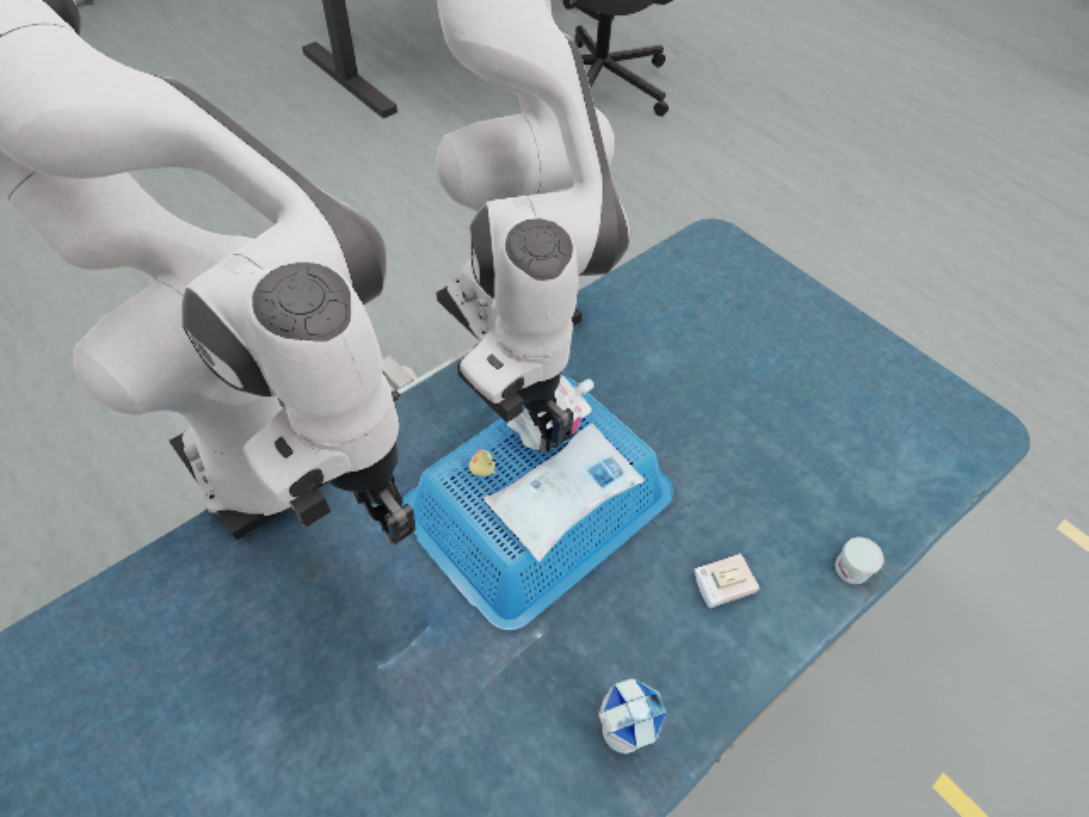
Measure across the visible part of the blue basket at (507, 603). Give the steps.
Actual span ≈ 33.2 cm
Opposite edges: (445, 573), (624, 423)
Span in the image = √((624 - 445)² + (573 - 423)²) = 234 px
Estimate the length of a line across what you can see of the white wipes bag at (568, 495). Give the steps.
Actual span ≈ 9.4 cm
Opposite edges: (544, 463), (585, 516)
Span in the image = √((585 - 544)² + (516 - 463)²) = 67 px
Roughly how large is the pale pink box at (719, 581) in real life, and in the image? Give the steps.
Actual span ≈ 7.8 cm
Opposite edges: (699, 589), (750, 571)
Span in the image = √((750 - 699)² + (589 - 571)²) = 54 px
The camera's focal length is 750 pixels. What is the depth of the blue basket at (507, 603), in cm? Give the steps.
Depth = focal length · actual span / span in the image = 750 · 33.2 / 234 = 106.4 cm
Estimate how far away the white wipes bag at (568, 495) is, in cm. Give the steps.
Depth = focal length · actual span / span in the image = 750 · 9.4 / 67 = 105.2 cm
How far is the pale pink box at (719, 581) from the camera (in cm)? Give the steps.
Depth = focal length · actual span / span in the image = 750 · 7.8 / 54 = 108.3 cm
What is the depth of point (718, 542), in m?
1.101
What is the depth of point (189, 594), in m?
1.026
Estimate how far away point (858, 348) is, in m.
1.333
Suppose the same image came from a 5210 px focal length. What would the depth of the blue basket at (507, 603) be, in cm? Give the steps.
Depth = focal length · actual span / span in the image = 5210 · 33.2 / 234 = 739.2 cm
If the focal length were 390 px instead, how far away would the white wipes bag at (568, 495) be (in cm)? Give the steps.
Depth = focal length · actual span / span in the image = 390 · 9.4 / 67 = 54.7 cm
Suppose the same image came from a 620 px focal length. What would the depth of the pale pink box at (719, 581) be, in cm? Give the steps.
Depth = focal length · actual span / span in the image = 620 · 7.8 / 54 = 89.6 cm
